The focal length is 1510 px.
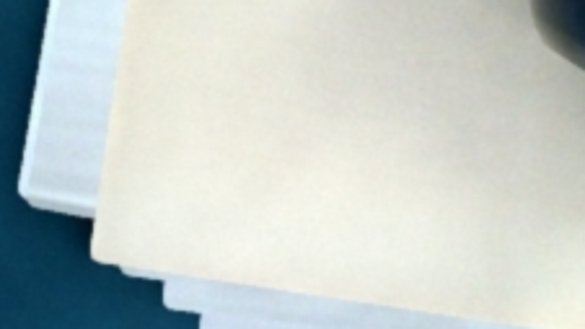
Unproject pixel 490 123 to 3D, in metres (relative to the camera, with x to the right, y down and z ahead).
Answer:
(0.027, -0.006, 0.207)

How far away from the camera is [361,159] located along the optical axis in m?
0.207

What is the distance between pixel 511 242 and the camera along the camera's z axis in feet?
0.691

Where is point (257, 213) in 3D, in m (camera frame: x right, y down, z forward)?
(-0.005, 0.007, 0.208)

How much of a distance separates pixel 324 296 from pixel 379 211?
1.4 cm

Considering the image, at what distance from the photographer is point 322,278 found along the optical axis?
21.0 centimetres

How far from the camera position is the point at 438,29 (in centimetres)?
20.3

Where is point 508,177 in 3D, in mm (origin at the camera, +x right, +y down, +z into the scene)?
(30, 2, 208)

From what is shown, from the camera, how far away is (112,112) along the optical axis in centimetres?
20.4

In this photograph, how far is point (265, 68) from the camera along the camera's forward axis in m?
0.203

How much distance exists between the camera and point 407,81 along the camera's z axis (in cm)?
20.5

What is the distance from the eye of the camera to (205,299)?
0.700 ft

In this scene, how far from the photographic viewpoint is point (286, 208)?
0.208m

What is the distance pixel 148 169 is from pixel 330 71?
0.092 ft
